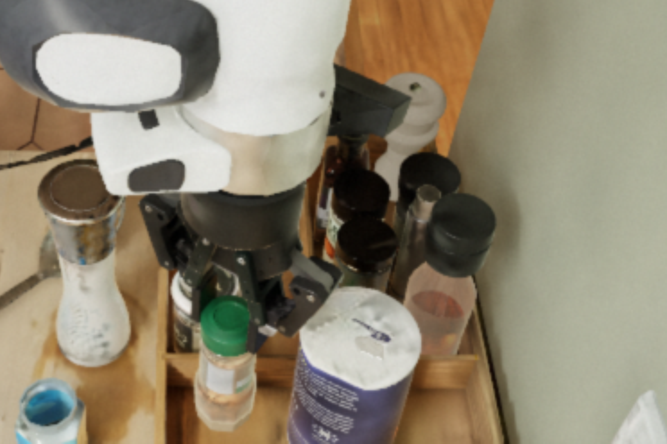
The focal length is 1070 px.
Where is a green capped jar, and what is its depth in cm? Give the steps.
Position in the image: (216, 398)
Opposite edges: (195, 383), (256, 390)
Size in the image = √((256 − 195)² + (390 − 383)²) = 61 px
Real size ≈ 4.4 cm
Distance from the camera = focal length × real size ÷ size in the image = 1070 × 4.4 ÷ 61 = 77.2 cm
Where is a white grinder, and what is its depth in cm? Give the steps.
Position in the image: (92, 344)
Opposite edges: (57, 311), (125, 306)
Size in the image = √((125 − 57)² + (311 − 306)²) = 68 px
Real size ≈ 5.6 cm
Distance from the camera = focal length × real size ÷ size in the image = 1070 × 5.6 ÷ 68 = 88.1 cm
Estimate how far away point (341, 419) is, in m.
0.76
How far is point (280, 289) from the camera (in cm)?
69.4
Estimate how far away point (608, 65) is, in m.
0.69
